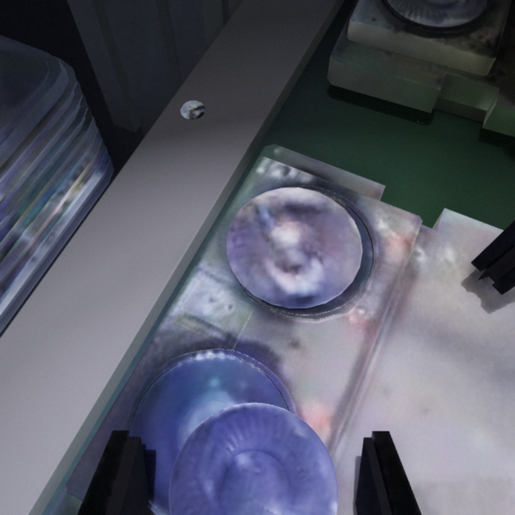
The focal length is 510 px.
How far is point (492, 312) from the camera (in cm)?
17.2
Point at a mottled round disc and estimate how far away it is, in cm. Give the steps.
Position in the image: (277, 248)
Edges: (226, 248), (361, 248)
Span in pixels = 361 − 226 = 135 px
Real span ≈ 4.5 cm
Distance from the camera = focal length × real span ÷ span in pixels = 510 × 4.5 ÷ 135 = 17.0 cm
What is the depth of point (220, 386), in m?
0.151
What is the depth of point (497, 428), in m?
0.155
